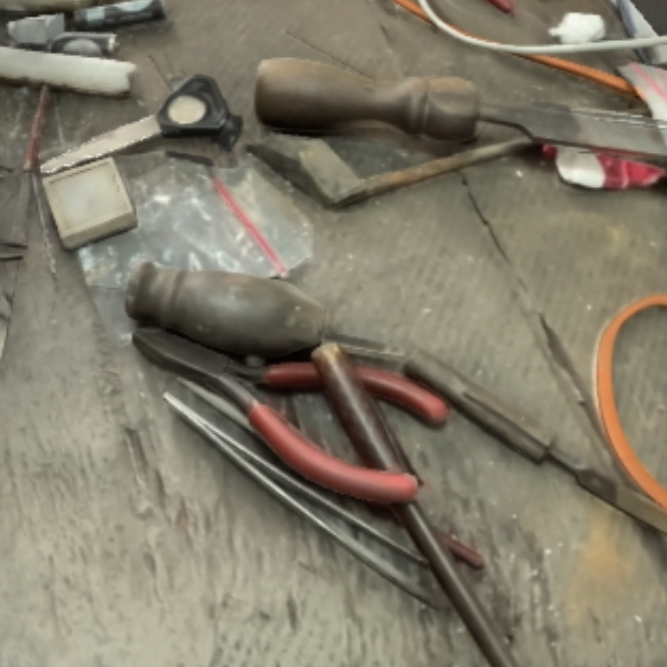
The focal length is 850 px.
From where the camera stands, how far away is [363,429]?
0.910 feet

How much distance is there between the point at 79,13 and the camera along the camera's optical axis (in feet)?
1.190

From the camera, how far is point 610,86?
382 millimetres

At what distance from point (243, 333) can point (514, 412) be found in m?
0.099

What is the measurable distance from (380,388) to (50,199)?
14.7 centimetres

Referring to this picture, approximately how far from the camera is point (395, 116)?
0.339 m

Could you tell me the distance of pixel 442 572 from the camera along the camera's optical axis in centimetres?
26.5

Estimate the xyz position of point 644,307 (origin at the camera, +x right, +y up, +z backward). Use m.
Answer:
(0.126, 0.008, -0.329)

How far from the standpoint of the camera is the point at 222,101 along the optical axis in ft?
1.135

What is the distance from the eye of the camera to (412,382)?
29.8 cm

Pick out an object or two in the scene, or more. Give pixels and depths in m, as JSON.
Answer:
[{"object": "brown wooden tool handle", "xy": [405, 111], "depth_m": 0.335}]

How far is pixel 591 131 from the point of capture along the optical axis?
1.092 feet

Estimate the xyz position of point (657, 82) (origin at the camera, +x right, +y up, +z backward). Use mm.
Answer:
(159, 120, -379)
